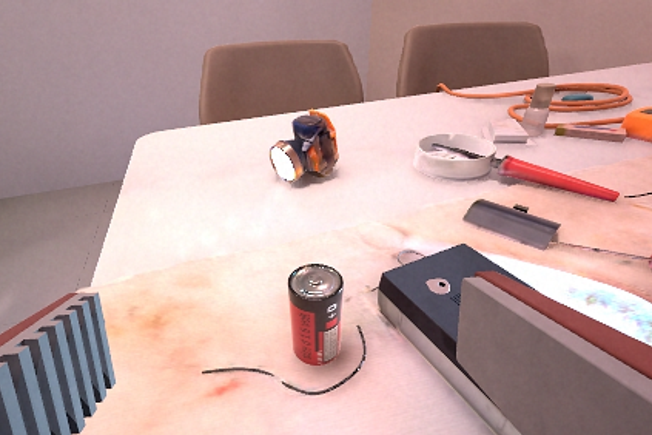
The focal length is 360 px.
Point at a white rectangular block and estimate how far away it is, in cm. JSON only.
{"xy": [515, 131], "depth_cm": 48.5}
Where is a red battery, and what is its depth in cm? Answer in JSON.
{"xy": [326, 313], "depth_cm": 19.6}
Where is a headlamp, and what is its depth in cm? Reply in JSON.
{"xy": [305, 145], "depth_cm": 41.4}
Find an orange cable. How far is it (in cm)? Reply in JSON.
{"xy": [563, 105], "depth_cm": 57.2}
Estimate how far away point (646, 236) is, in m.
0.302
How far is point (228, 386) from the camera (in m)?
0.216
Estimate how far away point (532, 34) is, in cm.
95.5
